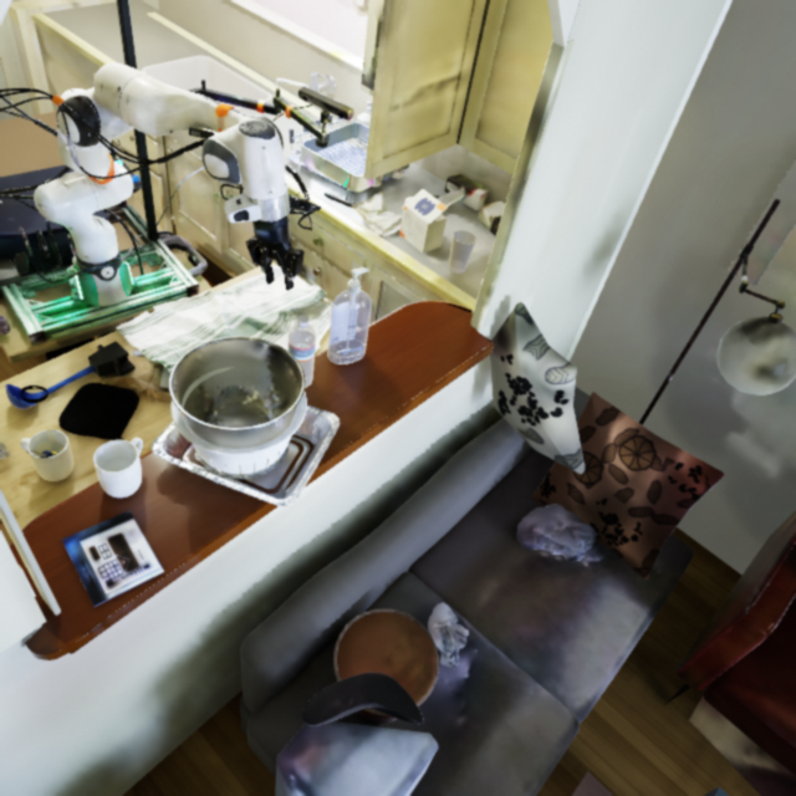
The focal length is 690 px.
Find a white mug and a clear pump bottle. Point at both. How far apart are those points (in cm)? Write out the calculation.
White mug: pixel (64, 462), depth: about 152.4 cm
Clear pump bottle: pixel (347, 323), depth: about 162.8 cm
Offset in the image plane: about 69.7 cm
Depth offset = 162.8 - 152.4 = 10.4 cm
Total distance = sqrt(offset in the image plane^2 + depth offset^2) = sqrt(69.7^2 + 10.4^2) = 70.5 cm
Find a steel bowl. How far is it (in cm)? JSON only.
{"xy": [255, 378], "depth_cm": 147.2}
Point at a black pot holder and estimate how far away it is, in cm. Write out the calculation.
Position in the image: (96, 401)
Opposite edges: (67, 404), (131, 417)
Size in pixels = sqrt((131 - 67)^2 + (417 - 404)^2) = 65 px
Physical size: about 16.3 cm
Distance from the camera = focal length * physical size / size in pixels = 690 * 16.3 / 65 = 173.0 cm
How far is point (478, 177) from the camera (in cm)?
265.1
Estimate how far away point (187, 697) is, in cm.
188.5
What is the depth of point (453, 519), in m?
2.14
